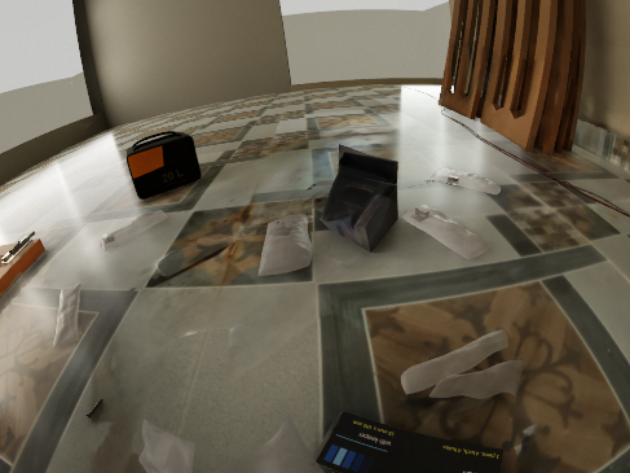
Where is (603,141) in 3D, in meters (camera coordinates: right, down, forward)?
(1.033, -0.307, 0.692)

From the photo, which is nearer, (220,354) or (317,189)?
(220,354)

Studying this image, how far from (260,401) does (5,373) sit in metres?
0.361

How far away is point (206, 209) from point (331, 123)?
31.75 inches

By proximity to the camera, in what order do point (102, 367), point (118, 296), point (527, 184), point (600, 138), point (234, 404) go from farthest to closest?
point (600, 138), point (527, 184), point (118, 296), point (102, 367), point (234, 404)

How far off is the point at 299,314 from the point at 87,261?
424 mm

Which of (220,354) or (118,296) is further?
(118,296)

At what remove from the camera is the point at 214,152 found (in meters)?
1.003

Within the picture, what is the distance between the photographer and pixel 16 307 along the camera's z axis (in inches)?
13.05

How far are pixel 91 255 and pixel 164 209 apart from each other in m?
0.202

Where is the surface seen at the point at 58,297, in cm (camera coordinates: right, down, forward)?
(-41.3, 10.7, 36.2)

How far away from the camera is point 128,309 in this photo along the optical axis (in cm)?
34.5

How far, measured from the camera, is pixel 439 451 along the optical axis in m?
0.169

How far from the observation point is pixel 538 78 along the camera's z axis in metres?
0.654

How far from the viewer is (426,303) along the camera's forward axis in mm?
326

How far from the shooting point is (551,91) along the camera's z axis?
0.678m

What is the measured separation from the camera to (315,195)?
0.602 m
